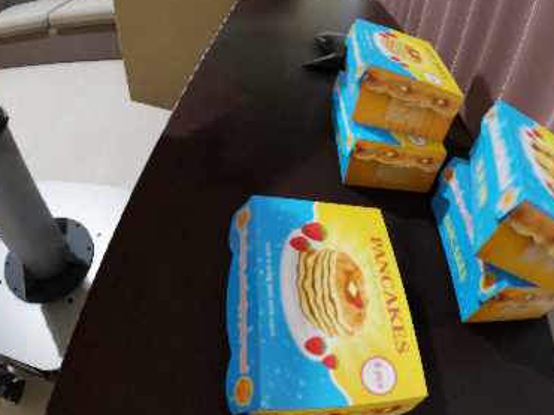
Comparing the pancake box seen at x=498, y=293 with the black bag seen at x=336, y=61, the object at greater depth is the black bag.
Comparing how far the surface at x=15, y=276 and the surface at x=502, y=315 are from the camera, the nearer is the surface at x=502, y=315.
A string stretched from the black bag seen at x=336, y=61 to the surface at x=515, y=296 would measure 516 millimeters.
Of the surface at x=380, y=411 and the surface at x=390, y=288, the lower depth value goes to the surface at x=380, y=411.
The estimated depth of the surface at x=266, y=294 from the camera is 225 millimeters.
